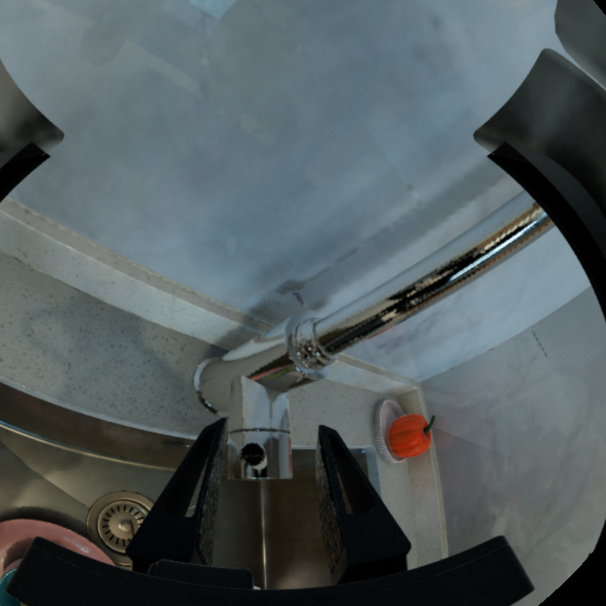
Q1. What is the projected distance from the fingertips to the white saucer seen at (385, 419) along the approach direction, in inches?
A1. I'd say 9.1 inches.

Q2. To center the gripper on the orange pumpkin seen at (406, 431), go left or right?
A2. That's right.

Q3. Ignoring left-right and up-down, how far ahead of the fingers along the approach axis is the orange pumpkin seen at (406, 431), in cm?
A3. About 18.8 centimeters along the axis.

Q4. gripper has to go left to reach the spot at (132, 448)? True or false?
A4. True.

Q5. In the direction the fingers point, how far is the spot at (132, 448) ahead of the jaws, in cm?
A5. About 10.9 centimeters, forward only.

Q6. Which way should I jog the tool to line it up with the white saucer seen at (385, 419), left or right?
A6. Confirmed: right.

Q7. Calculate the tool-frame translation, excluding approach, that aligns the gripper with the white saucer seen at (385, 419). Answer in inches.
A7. Go 6.9 inches right and 8.0 inches down.

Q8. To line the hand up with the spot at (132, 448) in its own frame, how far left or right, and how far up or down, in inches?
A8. Shift 5.6 inches left and 5.4 inches down.

